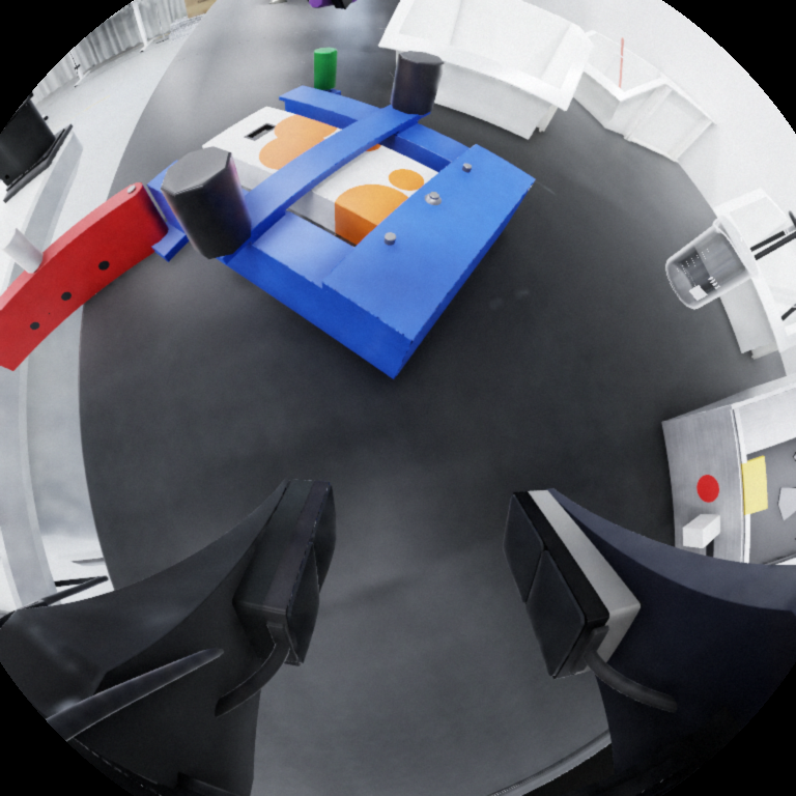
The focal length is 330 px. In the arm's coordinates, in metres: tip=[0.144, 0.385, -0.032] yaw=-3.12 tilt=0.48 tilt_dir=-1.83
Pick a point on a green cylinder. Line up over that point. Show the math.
Green cylinder: at (324, 57)
Spot straight below the gripper: (393, 500)
Offset right in the picture ≈ -0.050 m
Offset up in the picture ≈ 0.233 m
Picture right, in the arm's axes = (cos(yaw), sin(yaw)) = (cos(-3.12), sin(-3.12)) = (-1.000, -0.022)
Picture up, in the arm's axes = (-sin(yaw), cos(yaw)) = (0.022, -1.000)
Move = offset right × picture right + offset up × picture up = -0.050 × (-1.000, -0.022) + 0.233 × (0.022, -1.000) = (0.055, -0.232) m
Target = tip + move = (0.144, 0.385) + (0.055, -0.232) = (0.199, 0.153) m
Distance to move = √(0.055² + (-0.232)²) = 0.238 m
Lined up already (within 0.02 m)? 0.238 ≥ 0.02, so no
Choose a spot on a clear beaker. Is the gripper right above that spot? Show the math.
Clear beaker: at (714, 265)
Spot straight below the gripper: (393, 500)
Offset right in the picture ≈ 0.230 m
Offset up in the picture ≈ 0.138 m
Picture right, in the arm's axes = (cos(yaw), sin(yaw)) = (cos(-3.12), sin(-3.12)) = (-1.000, -0.022)
Picture up, in the arm's axes = (-sin(yaw), cos(yaw)) = (0.022, -1.000)
Move = offset right × picture right + offset up × picture up = 0.230 × (-1.000, -0.022) + 0.138 × (0.022, -1.000) = (-0.227, -0.143) m
Target = tip + move = (0.144, 0.385) + (-0.227, -0.143) = (-0.083, 0.242) m
Distance to move = √((-0.227)² + (-0.143)²) = 0.268 m
Lined up (within 0.02 m)? 0.268 ≥ 0.02, so no
